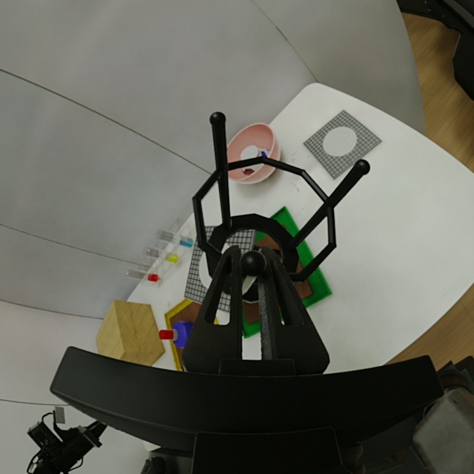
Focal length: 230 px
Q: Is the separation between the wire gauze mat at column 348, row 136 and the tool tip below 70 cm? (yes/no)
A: Yes.
